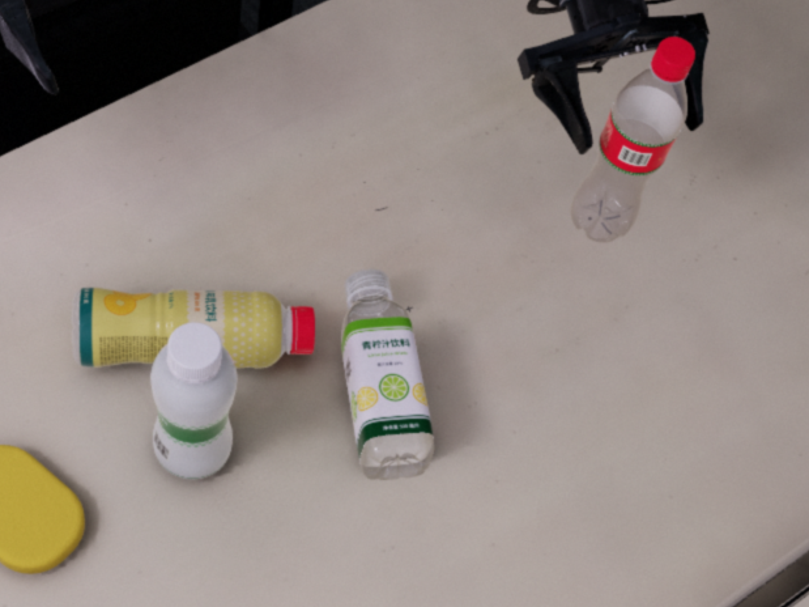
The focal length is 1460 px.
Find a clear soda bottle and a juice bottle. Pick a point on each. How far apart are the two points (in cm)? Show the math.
Clear soda bottle: pixel (638, 128), depth ≈ 117.3 cm
Juice bottle: pixel (397, 376), depth ≈ 117.9 cm
Offset across the image ≈ 27.7 cm
Depth offset = 117.9 - 117.3 = 0.6 cm
Total distance = √(offset across the image² + depth offset²) = √(27.7² + 0.6²) = 27.7 cm
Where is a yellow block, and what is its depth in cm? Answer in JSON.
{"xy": [24, 514], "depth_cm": 113.7}
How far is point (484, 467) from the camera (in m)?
1.22
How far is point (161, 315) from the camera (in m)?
1.18
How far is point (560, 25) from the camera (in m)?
1.43
